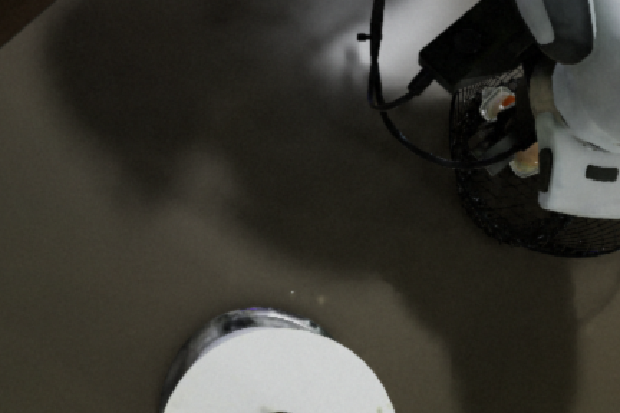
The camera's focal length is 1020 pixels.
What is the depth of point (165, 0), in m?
0.958
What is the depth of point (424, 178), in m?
0.914
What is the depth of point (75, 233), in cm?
92.1
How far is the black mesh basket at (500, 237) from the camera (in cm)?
87.6
